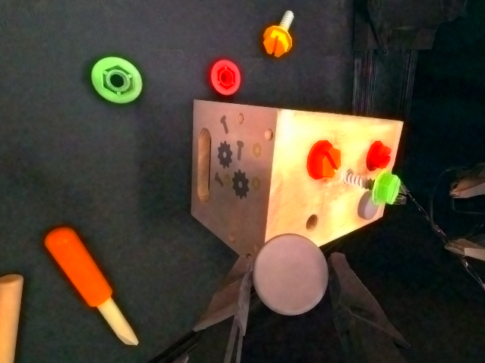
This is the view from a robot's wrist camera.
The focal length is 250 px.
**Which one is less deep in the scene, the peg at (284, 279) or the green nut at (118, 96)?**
the peg

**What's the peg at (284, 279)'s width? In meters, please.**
0.032 m

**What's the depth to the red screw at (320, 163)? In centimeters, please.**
19.5 cm

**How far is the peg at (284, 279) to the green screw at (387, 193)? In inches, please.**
5.6 in

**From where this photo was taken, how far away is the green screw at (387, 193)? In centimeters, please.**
21.1 cm

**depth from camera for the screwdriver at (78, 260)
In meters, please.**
0.206 m

